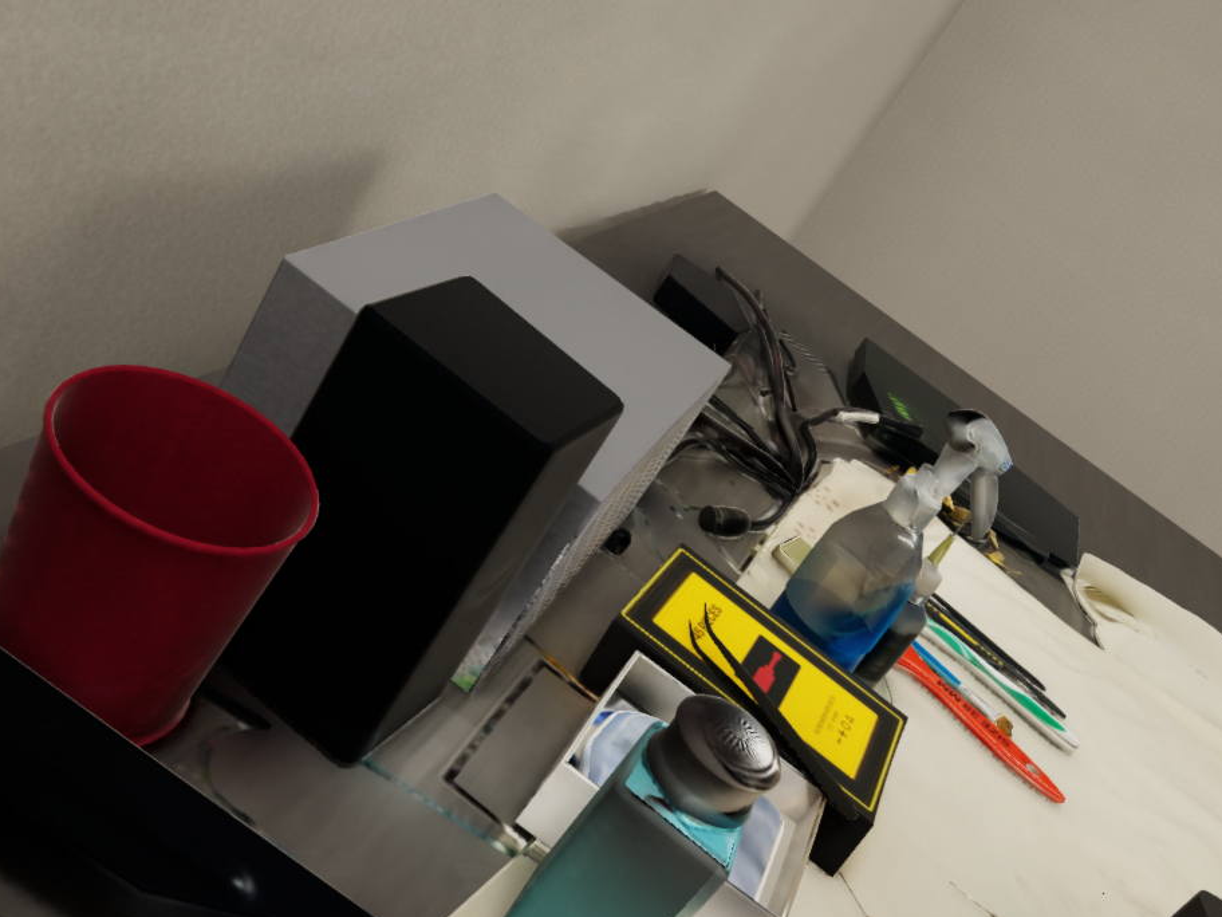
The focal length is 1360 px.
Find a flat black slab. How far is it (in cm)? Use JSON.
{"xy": [70, 825], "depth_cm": 38.6}
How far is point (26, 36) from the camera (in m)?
0.457
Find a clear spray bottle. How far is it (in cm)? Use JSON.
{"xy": [860, 590], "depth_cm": 67.8}
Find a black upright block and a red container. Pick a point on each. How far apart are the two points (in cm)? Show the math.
Black upright block: pixel (359, 606), depth ≈ 47.9 cm
Red container: pixel (153, 515), depth ≈ 49.0 cm
Gap in the image plane ≈ 8.2 cm
Depth gap = 49.0 - 47.9 = 1.1 cm
Distance = √(gap in the image plane² + depth gap²) = √(8.2² + 1.1²) = 8.3 cm
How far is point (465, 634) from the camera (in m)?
0.520
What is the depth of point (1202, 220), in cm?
214.5
